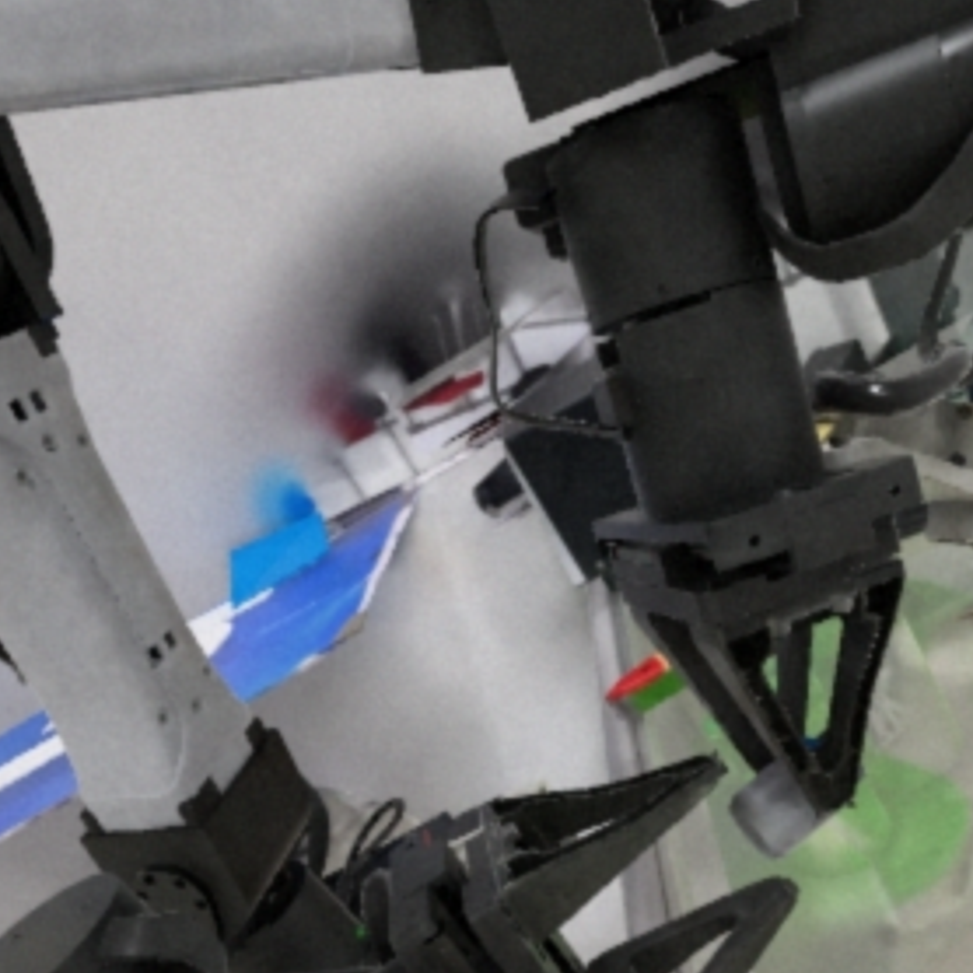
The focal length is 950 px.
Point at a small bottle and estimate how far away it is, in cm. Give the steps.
Pixel: (768, 831)
Opposite edges: (755, 777), (808, 838)
Span in the image = √((808 − 755)² + (838 − 777)²) = 81 px
Physical span ≈ 2.4 cm
Depth = focal length × physical span ÷ span in the image = 950 × 2.4 ÷ 81 = 28.1 cm
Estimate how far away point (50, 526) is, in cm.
34.0
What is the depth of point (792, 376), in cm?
26.7
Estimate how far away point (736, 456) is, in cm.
26.0
